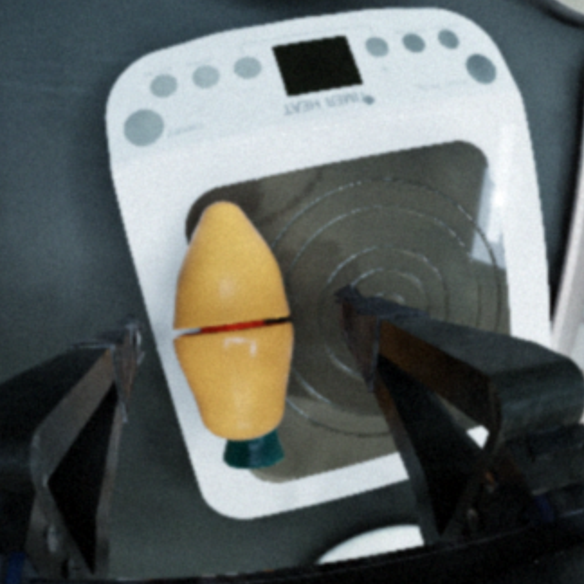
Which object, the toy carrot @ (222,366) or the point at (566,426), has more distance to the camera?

the toy carrot @ (222,366)

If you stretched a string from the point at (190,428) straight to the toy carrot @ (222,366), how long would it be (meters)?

0.054m

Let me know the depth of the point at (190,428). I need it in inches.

7.1in

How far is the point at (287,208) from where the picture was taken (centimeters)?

16.8cm

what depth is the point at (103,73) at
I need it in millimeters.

180mm

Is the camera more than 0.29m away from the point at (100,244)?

no

